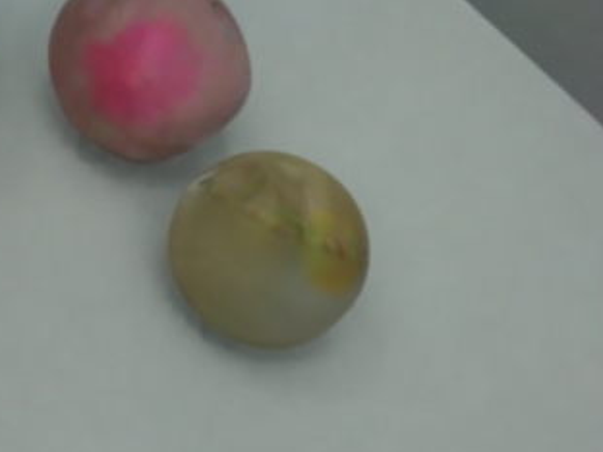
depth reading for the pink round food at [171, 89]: 0.304 metres
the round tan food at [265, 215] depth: 0.288 metres
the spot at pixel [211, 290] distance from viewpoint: 0.292 metres
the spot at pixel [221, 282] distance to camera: 0.289 metres
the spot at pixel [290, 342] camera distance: 0.307 metres
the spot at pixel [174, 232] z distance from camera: 0.303 metres
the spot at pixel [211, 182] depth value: 0.302 metres
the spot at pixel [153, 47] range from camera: 0.301 metres
